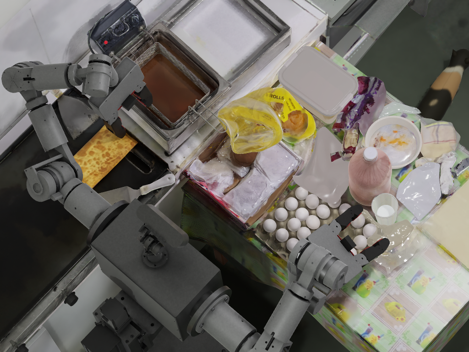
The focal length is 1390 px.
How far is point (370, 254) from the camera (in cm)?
416.7
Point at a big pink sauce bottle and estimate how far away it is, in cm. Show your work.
Location: (362, 174)
Edges: (349, 176), (391, 176)
Size in the image = 391 - 349 = 42 px
True size ≈ 12.8 cm
Distance = focal length * true size / size in the image = 1390 * 12.8 / 42 = 423.6 cm
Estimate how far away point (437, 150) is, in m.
4.450
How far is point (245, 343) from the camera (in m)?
3.734
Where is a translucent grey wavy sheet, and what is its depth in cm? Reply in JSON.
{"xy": [331, 177], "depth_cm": 440.9}
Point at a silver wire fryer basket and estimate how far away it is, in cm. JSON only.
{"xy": [163, 49], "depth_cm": 444.0}
